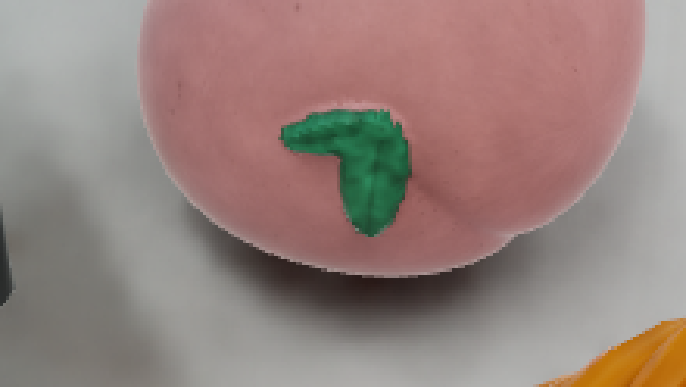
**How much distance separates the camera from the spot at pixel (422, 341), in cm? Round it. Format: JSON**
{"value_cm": 22}

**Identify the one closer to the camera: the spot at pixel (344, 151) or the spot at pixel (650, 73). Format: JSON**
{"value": "spot at pixel (344, 151)"}

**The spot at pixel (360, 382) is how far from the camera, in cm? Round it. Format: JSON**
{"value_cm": 21}

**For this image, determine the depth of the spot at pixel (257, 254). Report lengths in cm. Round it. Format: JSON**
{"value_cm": 23}

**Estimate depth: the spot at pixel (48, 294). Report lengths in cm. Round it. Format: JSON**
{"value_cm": 23}

